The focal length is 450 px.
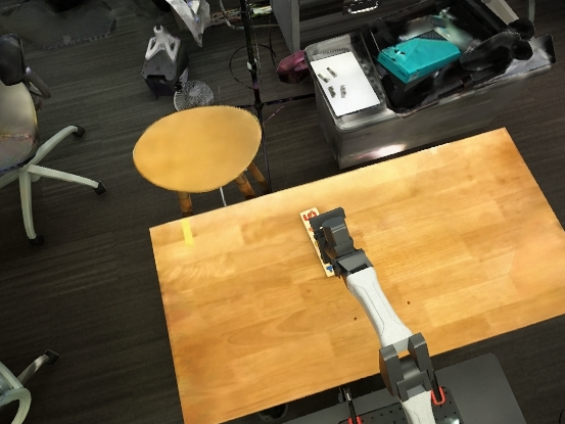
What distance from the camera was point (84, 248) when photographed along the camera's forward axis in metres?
2.215

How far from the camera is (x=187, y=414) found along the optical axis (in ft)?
3.885

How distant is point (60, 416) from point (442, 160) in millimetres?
1867

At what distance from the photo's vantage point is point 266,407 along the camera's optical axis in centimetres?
118.0

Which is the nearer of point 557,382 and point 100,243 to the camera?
point 557,382

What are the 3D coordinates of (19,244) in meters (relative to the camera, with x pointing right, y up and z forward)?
(-1.311, -0.163, 2.242)

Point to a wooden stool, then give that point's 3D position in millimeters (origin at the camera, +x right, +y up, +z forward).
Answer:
(227, 146), at (-178, 212, 1446)

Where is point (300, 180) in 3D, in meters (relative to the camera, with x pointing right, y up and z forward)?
(0.095, 0.163, 2.294)

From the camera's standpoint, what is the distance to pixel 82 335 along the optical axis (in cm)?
205.4

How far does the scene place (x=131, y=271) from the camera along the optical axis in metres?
2.158

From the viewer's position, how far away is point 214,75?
2580mm

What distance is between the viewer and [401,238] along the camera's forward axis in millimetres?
1335

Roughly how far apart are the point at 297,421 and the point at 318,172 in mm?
1378

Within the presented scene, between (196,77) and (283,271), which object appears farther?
(196,77)

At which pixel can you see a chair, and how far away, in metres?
[12, 125], 1.812 metres

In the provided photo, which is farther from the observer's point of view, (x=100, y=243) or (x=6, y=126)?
(x=100, y=243)

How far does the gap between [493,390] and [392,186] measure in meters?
0.632

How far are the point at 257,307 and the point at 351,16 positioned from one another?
156.1 cm

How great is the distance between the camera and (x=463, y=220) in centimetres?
134.7
